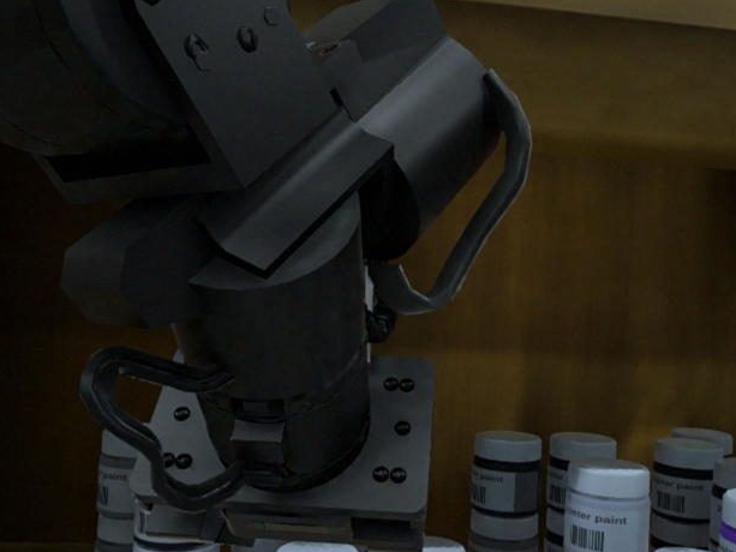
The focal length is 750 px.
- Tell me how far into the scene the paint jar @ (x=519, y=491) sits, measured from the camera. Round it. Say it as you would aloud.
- Forty-nine centimetres.
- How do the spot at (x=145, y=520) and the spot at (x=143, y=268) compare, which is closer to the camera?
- The spot at (x=143, y=268).
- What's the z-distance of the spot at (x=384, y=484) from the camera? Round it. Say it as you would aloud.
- Twenty-six centimetres.
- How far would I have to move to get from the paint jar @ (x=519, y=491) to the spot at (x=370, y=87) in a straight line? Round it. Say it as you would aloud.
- Thirty-five centimetres.
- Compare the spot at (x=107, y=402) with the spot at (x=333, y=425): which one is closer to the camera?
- The spot at (x=107, y=402).
